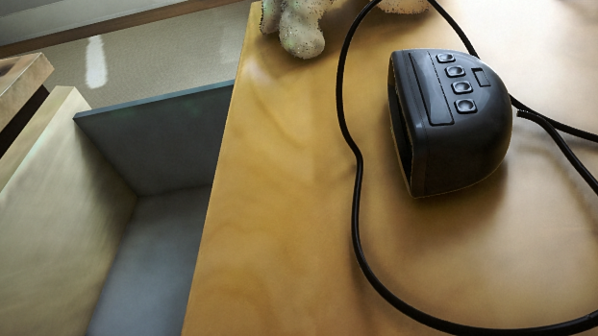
<question>Does the black alarm clock at (469, 126) measure less than 4.2 cm from side to side? Return a boolean.</question>
<answer>false</answer>
